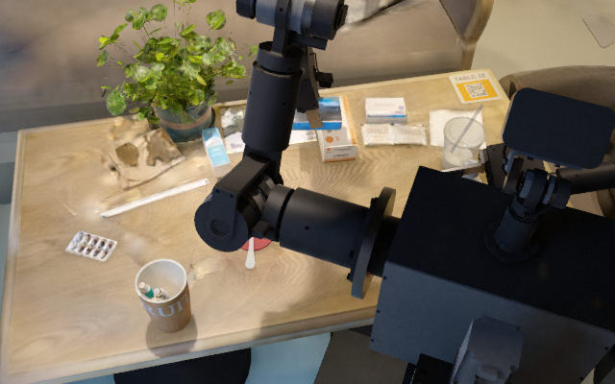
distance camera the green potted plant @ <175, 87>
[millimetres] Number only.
1413
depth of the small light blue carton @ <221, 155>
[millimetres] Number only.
1448
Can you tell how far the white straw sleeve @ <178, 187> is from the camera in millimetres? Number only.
1438
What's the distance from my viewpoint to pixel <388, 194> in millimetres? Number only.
921
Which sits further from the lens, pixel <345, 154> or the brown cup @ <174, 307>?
pixel <345, 154>
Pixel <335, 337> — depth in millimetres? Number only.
1644
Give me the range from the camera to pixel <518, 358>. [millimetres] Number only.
696
